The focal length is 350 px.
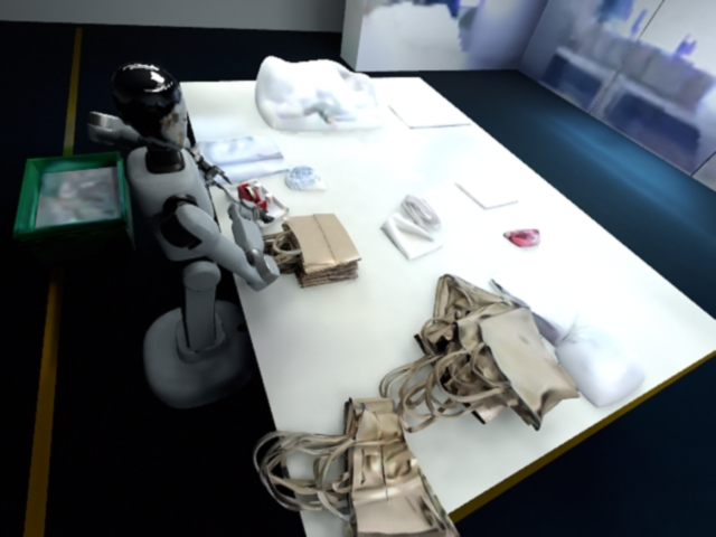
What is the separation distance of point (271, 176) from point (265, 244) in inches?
25.86

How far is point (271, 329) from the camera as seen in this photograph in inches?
56.36

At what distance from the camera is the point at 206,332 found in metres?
1.69

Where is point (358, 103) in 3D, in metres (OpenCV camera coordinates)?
(0.004, -1.213, 2.547)

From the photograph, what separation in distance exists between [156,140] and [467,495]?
1470 mm

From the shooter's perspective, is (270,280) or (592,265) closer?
(270,280)

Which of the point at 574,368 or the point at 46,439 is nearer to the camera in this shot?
the point at 574,368

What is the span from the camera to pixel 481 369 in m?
1.31

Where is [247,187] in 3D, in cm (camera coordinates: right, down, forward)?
(-58.3, -42.9, 183.4)

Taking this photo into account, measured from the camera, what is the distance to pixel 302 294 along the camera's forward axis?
5.148 feet

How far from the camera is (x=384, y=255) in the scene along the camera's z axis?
1.81m

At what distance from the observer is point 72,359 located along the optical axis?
1.96 metres

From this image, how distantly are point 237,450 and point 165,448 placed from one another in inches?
14.07

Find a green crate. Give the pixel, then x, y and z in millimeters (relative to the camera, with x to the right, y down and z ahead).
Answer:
[72, 203], at (-2014, -461, 2440)

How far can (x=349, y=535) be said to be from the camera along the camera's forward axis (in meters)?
1.02

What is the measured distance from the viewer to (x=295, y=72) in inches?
98.09

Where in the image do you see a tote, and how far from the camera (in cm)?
[413, 391], 130.2 cm

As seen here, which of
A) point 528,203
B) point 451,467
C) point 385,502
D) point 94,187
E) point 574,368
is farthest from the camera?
point 94,187

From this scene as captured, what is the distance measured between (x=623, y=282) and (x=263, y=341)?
6.499 ft
